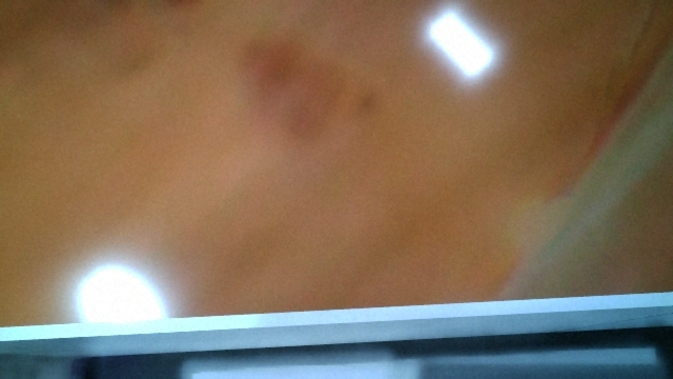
Q1. From the camera, how far is point <360, 372>? Answer in inches. Round it.
A1. ~7 inches

Q2. From the camera, how far is point <300, 345>? Answer in inches. Round it.
A2. ~7 inches

Q3. From the camera, how far is point <531, 312>? Answer in inches. Round it.
A3. ~4 inches

Q4. From the camera, how far is point <623, 370>? Answer in inches. Round it.
A4. ~7 inches

